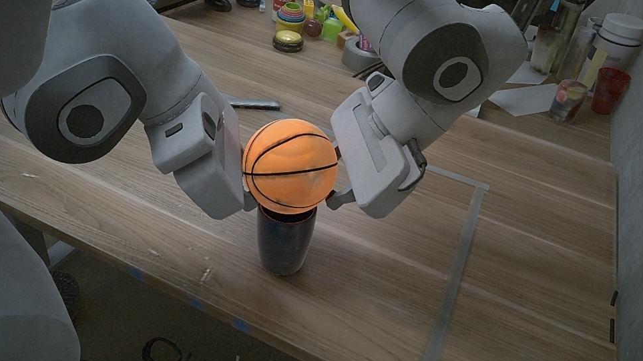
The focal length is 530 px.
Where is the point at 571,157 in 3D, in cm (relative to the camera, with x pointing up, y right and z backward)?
(4.7, 52.2, -111.4)

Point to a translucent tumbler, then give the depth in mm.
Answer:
(549, 39), 1492 mm

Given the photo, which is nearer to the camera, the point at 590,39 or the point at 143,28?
the point at 143,28

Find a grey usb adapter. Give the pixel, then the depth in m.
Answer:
[238,105], 1.091 m

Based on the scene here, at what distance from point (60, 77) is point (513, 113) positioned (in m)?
1.135

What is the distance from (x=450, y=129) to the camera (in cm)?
114.2

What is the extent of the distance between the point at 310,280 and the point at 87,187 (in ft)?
1.289

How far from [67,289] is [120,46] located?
134.9 cm

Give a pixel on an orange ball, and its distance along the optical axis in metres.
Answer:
[306,174], 0.619 metres

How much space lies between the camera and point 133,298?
1.747m

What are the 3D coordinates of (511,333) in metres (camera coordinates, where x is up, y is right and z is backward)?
(-0.209, 0.259, -0.727)

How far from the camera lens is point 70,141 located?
1.607 ft

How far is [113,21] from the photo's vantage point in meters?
0.493

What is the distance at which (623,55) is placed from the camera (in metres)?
1.410

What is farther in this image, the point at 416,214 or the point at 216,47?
the point at 216,47

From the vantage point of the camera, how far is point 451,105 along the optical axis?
60.4 centimetres

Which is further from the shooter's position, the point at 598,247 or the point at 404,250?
the point at 598,247

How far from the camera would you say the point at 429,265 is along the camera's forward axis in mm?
811

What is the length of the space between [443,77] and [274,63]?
81.3cm

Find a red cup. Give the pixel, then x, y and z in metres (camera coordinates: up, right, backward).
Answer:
(604,84), at (0.246, 0.725, -1.371)

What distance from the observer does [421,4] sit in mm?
522
